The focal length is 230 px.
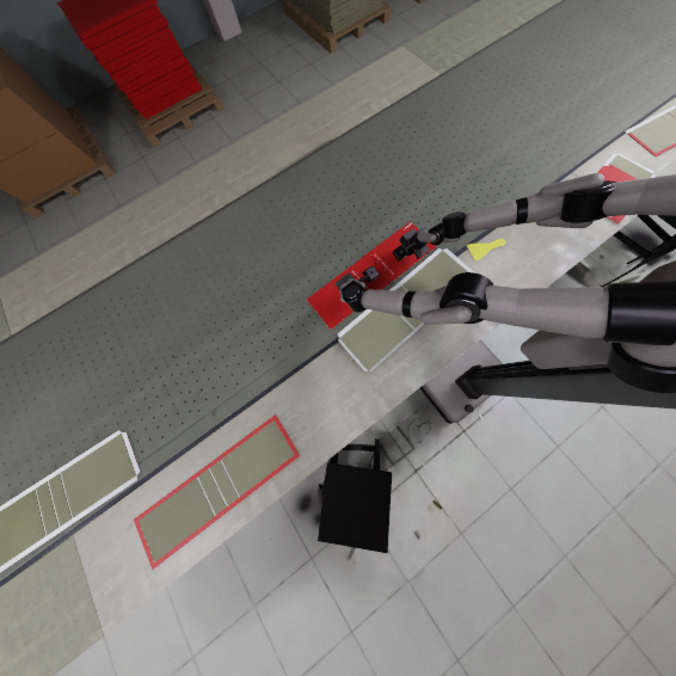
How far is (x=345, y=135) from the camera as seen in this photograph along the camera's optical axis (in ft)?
3.524

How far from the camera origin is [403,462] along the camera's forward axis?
1.519 meters

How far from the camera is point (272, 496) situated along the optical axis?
2.633ft

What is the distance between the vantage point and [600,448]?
1438 millimetres

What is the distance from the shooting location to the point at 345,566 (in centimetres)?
144.7

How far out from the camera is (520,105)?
1.029m

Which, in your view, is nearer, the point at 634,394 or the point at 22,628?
the point at 634,394

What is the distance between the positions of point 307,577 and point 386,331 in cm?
156.2

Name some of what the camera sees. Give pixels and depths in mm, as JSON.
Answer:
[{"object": "black stool", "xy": [343, 507], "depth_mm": 1003}, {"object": "grey perforated conveyor belt", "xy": [603, 59], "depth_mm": 1044}]

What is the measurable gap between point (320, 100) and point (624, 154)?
1.427 m

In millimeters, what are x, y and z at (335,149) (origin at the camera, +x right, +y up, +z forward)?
(-13, 916, 1062)

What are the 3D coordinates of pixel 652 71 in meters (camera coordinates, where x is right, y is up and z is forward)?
(1.540, 1.312, 1.007)

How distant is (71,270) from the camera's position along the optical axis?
104.3 centimetres

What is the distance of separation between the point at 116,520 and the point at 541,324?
1.311 metres

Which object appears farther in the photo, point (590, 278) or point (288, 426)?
point (590, 278)

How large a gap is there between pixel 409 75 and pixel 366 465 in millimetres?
2227

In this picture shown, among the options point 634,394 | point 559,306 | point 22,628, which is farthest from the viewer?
point 22,628

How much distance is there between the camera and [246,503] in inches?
31.71
